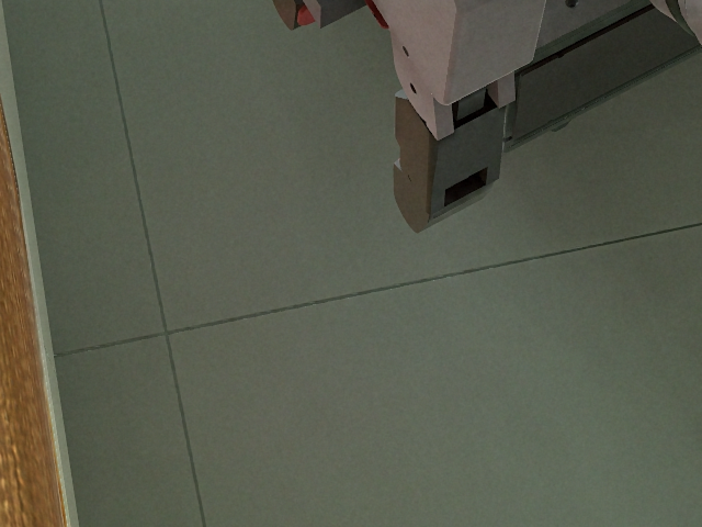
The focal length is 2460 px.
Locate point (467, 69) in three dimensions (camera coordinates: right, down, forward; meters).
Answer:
(0.049, -0.081, 1.032)

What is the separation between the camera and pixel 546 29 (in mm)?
1820

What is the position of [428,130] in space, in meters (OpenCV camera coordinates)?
(0.035, -0.060, 1.115)

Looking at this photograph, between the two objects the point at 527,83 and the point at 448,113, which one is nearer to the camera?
the point at 448,113

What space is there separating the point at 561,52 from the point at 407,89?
754mm

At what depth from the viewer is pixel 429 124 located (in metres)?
1.11

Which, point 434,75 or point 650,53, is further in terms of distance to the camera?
point 650,53

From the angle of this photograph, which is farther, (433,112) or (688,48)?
(688,48)

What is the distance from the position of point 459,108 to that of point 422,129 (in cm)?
2.6

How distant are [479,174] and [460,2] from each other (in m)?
0.24

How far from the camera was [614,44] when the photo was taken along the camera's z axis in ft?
6.18

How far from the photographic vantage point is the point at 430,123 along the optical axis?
1105mm

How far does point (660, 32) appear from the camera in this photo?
1.91m

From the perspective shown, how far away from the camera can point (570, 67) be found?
1.88 meters

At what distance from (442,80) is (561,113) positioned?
928 millimetres

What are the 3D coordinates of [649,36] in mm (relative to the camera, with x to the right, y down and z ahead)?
(232, -175, 1909)

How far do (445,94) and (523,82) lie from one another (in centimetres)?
81.2

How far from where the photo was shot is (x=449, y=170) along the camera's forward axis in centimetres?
115.7

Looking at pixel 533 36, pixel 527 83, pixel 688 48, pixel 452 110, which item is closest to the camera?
pixel 533 36

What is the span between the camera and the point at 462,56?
3.330 feet

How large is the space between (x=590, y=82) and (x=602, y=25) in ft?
0.32

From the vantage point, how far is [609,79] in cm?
194.8

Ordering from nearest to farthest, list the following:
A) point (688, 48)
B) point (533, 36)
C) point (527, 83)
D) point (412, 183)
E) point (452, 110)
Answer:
point (533, 36)
point (452, 110)
point (412, 183)
point (527, 83)
point (688, 48)
